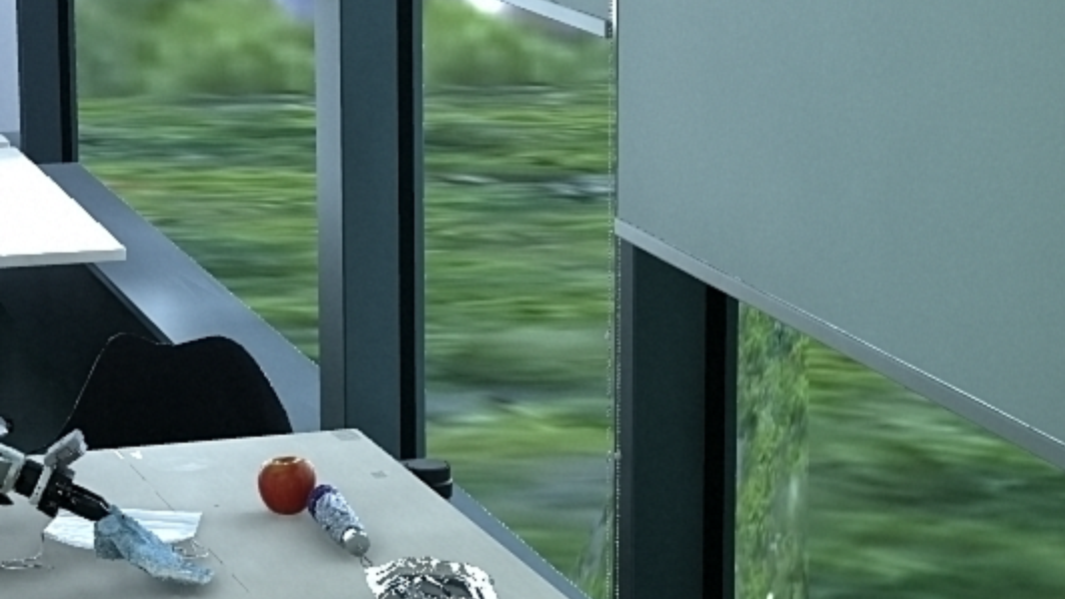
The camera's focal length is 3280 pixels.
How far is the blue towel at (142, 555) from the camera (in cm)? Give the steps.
Actual size ≈ 15.0 cm
Edges: (94, 523), (184, 584)
Size in pixels = √((184 - 94)² + (584 - 523)²) = 109 px
Depth = focal length · actual size / size in pixels = 3280 · 15.0 / 109 = 451.4 cm
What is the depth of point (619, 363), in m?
4.896
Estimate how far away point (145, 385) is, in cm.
562.6
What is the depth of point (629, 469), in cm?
488.3
